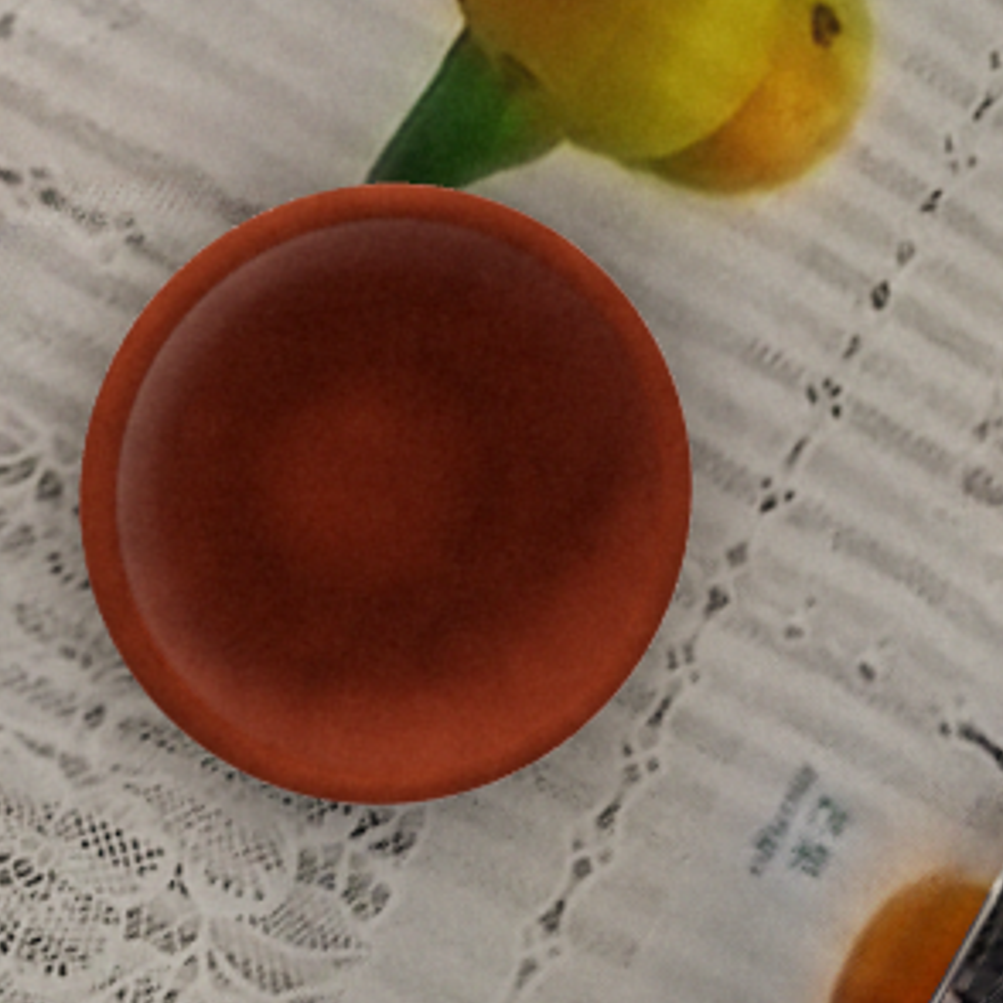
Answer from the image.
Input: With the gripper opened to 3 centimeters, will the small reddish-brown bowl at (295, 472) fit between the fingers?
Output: no
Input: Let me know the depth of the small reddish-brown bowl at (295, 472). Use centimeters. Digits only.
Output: 24.5
